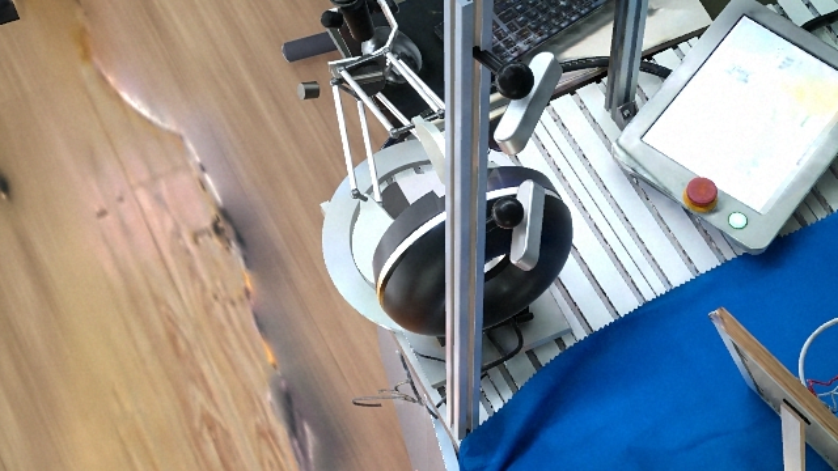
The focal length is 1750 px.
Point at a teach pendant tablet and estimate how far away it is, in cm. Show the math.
Position in the image: (781, 100)
Endpoints: (675, 68), (820, 177)
Span in the image = sqrt((820 - 675)^2 + (177 - 68)^2) = 181 px
Real span ≈ 24.0 cm
Distance from the camera = focal length * real span / span in the image = 1750 * 24.0 / 181 = 232.0 cm
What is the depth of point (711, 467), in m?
2.089
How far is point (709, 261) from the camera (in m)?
2.229
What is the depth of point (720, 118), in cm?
228.4
